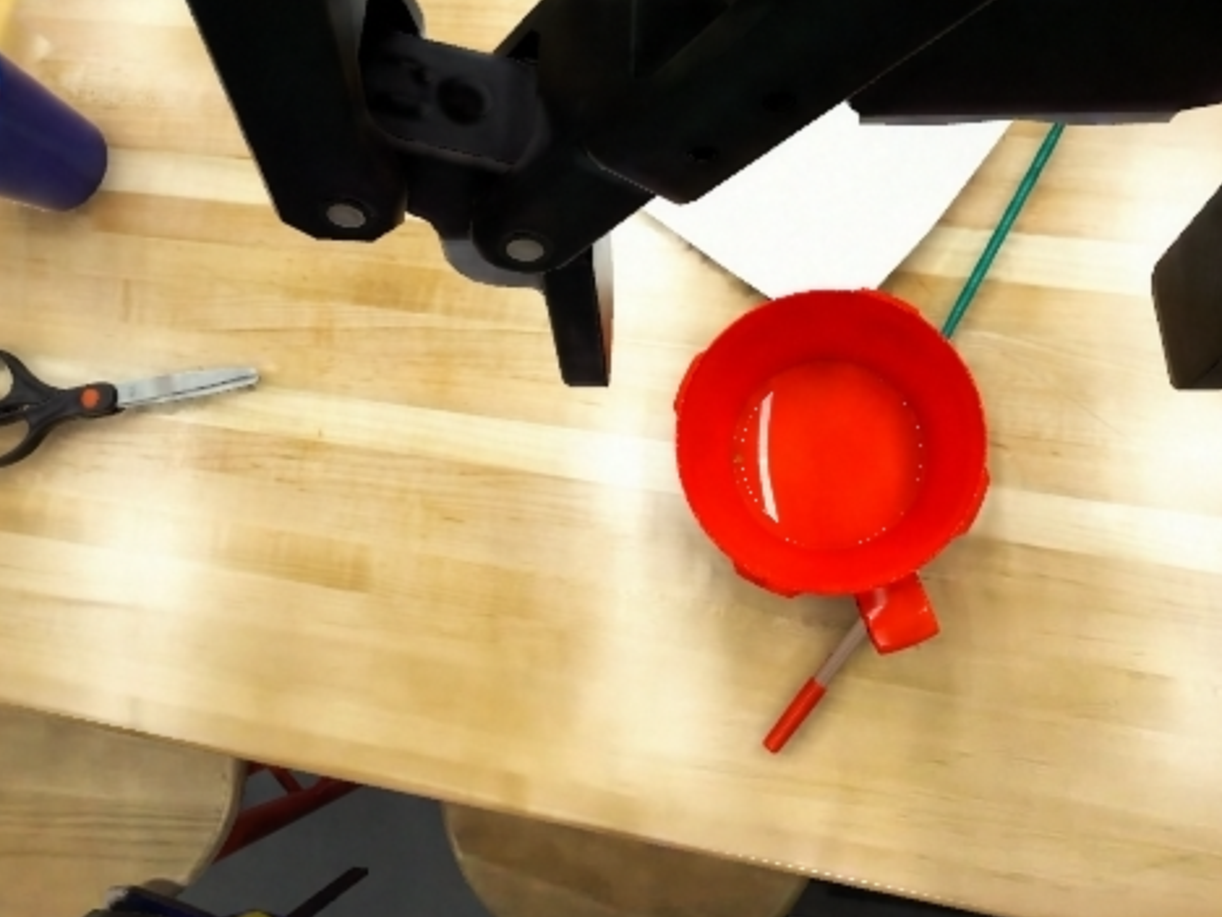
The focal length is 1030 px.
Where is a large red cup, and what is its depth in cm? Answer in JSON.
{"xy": [847, 403], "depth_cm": 52.6}
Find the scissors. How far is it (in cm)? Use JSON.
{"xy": [103, 395], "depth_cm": 58.6}
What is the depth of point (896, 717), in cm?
51.1
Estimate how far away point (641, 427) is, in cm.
54.8
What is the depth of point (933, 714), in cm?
50.8
